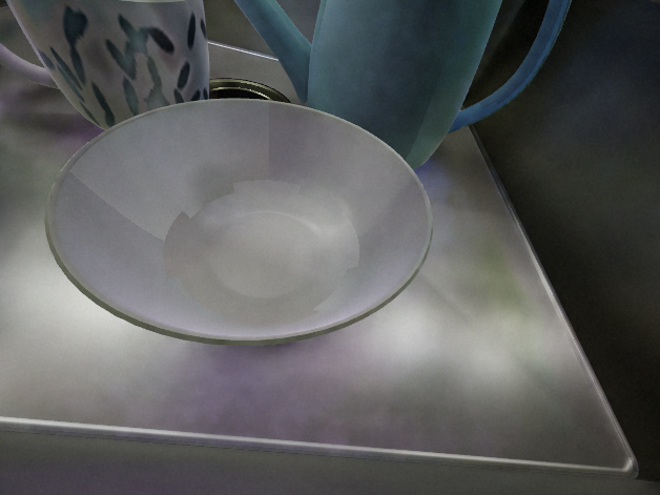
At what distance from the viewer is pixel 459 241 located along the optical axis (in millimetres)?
199

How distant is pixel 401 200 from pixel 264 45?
302 mm

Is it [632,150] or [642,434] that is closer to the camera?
[642,434]

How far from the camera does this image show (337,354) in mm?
133

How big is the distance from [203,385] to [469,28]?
9.48 inches

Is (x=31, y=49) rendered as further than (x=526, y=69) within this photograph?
Yes

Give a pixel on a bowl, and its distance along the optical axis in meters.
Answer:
(221,246), 0.154 meters

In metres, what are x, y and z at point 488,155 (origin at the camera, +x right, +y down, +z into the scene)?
(0.171, -0.100, 0.279)

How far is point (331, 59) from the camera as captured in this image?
18.0 cm

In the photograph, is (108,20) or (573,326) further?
(573,326)

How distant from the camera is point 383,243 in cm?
14.5

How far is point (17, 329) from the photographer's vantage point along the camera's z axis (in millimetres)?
114

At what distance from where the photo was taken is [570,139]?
190 millimetres

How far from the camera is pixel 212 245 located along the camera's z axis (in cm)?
15.4

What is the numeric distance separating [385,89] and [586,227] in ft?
0.528

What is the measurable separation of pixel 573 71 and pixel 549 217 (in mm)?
112

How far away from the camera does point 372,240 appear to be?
154mm

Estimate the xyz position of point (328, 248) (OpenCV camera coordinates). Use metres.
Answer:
(-0.001, 0.001, 0.166)
